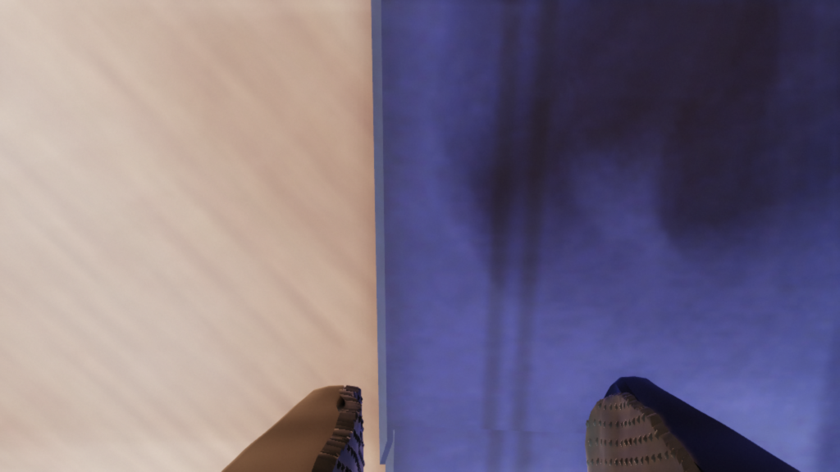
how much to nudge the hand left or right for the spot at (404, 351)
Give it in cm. Left by 0.7 centimetres
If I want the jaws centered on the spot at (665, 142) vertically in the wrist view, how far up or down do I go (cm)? Up by 2.0 centimetres
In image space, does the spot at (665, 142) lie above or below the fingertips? Above
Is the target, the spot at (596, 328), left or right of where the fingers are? Right
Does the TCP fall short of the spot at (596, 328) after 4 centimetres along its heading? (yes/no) No
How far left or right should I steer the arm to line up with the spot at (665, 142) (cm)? Right by 2.2 centimetres
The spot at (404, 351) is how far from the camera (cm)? 10.9 centimetres
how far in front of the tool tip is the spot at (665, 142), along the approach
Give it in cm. 2.7 centimetres
